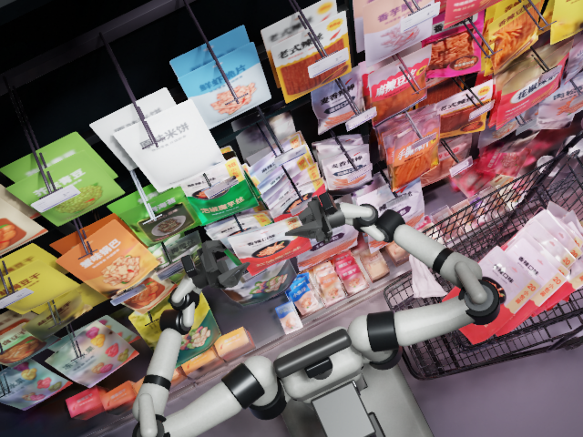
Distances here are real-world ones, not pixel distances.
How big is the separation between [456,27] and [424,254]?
0.61 m

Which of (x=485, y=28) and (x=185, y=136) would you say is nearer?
(x=185, y=136)

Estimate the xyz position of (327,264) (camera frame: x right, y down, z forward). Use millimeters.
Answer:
(139, 177, 2768)

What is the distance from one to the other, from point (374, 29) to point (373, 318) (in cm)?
62.6

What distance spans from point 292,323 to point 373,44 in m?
1.44

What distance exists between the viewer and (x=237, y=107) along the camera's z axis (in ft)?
5.20

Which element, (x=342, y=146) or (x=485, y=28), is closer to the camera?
(x=485, y=28)

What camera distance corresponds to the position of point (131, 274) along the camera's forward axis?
6.051 feet

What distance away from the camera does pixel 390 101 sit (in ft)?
6.16

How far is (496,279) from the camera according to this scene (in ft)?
6.93

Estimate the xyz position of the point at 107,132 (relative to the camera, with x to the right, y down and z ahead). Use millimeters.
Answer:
(-372, -174, 1462)

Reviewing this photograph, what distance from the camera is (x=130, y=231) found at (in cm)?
181.0

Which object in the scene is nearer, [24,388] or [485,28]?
[485,28]

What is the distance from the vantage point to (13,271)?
167.7cm

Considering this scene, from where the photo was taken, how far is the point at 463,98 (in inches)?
80.38

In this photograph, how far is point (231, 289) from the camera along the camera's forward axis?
8.143 feet

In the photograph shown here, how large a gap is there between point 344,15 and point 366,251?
1.43 metres
